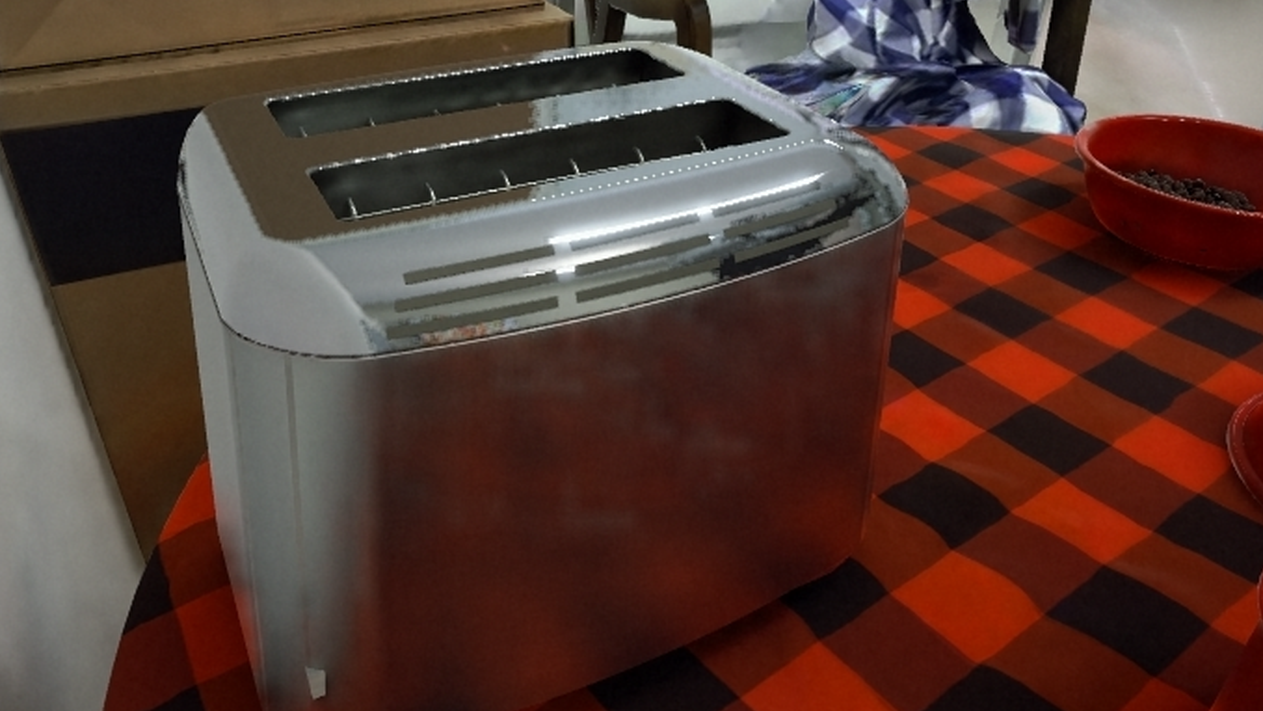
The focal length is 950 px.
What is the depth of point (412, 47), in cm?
94.8
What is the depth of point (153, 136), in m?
0.879
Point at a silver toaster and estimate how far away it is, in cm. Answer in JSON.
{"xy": [419, 389], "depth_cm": 23.0}
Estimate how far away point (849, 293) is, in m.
0.285
